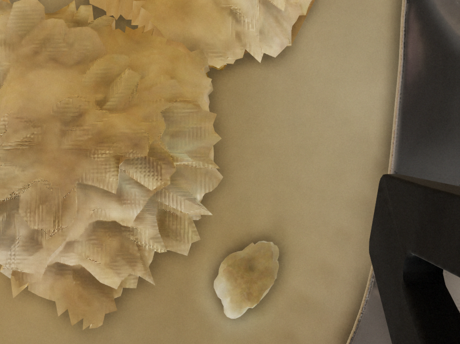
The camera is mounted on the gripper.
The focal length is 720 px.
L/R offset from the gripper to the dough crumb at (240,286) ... Right by 2.1cm
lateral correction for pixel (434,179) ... Right
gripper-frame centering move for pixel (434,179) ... Right by 6.5cm, then down by 1.6cm
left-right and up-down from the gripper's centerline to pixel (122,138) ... Left by 0.4cm, then up by 0.8cm
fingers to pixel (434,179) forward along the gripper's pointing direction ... 4.5cm
